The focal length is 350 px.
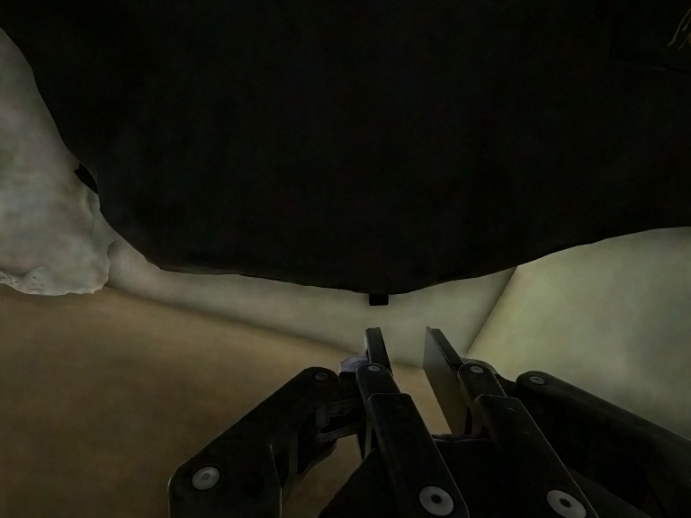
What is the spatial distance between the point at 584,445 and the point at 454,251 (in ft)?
0.279

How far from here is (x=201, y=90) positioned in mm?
121

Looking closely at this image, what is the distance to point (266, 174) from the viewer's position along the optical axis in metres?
0.131

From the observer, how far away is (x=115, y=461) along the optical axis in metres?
0.118

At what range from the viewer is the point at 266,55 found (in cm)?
11.8

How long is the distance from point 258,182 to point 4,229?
12.3cm

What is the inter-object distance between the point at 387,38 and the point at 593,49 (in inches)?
2.68

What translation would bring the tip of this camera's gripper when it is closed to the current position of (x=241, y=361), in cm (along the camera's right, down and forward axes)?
(-8.2, 1.2, 1.6)

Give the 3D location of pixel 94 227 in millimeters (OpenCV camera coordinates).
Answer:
(-129, -16, 178)

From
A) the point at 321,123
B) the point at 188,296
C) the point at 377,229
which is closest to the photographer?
the point at 321,123

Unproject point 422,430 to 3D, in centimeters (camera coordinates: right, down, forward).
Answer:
(1.8, 4.0, 8.1)

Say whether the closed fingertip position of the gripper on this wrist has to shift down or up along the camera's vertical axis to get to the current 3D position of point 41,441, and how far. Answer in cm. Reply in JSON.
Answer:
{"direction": "down", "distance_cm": 1.8}

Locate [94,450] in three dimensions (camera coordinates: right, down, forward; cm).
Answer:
(-8.6, 6.5, 11.9)

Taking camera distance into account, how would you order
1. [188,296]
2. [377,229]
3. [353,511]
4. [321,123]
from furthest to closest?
[188,296], [377,229], [321,123], [353,511]

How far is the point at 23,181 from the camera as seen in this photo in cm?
16.0

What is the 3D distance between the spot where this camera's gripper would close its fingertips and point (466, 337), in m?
0.083

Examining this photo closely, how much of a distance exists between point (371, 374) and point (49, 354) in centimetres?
13.6

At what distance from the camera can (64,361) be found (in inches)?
5.72

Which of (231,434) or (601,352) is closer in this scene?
(231,434)

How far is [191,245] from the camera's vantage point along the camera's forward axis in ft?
0.464

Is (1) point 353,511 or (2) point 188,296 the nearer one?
(1) point 353,511

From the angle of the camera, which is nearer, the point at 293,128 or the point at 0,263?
the point at 293,128

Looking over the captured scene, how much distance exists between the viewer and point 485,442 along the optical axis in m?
0.089

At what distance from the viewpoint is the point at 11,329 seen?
0.150 meters

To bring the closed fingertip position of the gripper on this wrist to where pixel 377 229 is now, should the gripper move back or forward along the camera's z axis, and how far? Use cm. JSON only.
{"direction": "back", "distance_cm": 1.9}

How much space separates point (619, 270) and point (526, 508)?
125 mm

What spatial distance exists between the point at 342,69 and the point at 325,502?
0.158m
